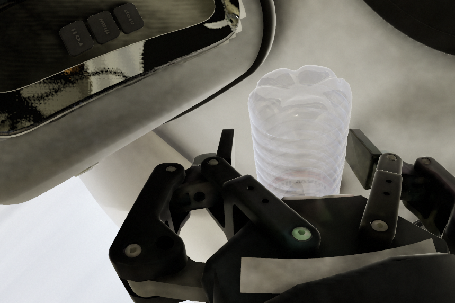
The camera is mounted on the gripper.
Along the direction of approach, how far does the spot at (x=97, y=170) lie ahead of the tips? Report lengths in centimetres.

About 9.0 cm along the axis.

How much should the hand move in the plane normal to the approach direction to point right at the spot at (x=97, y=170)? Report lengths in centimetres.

To center the spot at (x=97, y=170) on the tool axis, the gripper moves 20.5 cm left and 8.6 cm down.

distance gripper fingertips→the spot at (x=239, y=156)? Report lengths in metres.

The gap is 0.103 m.

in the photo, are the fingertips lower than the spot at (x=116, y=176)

No.

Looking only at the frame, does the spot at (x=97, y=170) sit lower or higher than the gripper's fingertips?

The spot at (x=97, y=170) is lower in the frame.

